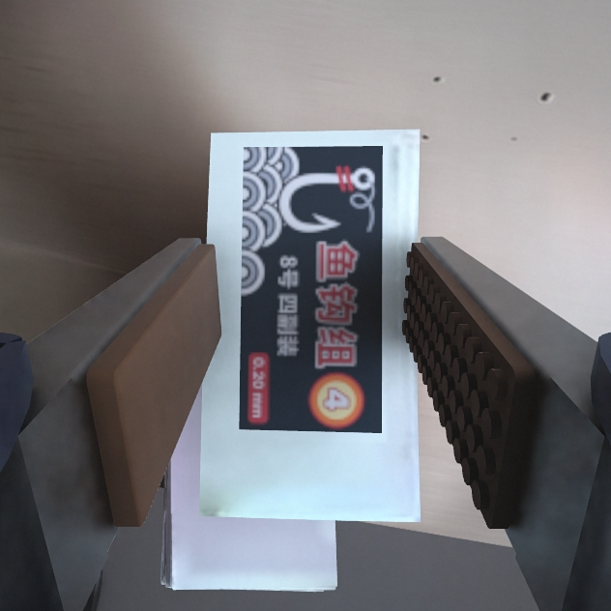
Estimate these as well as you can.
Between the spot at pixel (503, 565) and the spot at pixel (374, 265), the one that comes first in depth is the spot at pixel (374, 265).
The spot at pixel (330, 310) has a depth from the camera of 10 cm.
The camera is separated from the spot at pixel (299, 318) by 10 cm.
